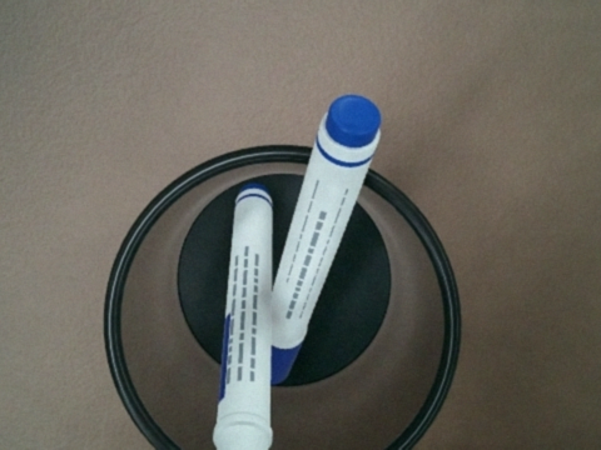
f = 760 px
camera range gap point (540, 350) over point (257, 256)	4.8 cm
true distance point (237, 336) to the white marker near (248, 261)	3.2 cm
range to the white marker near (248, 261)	23.9 cm
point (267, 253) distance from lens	24.6 cm
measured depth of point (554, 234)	28.8 cm
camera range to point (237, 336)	21.3 cm
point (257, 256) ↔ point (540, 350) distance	12.0 cm
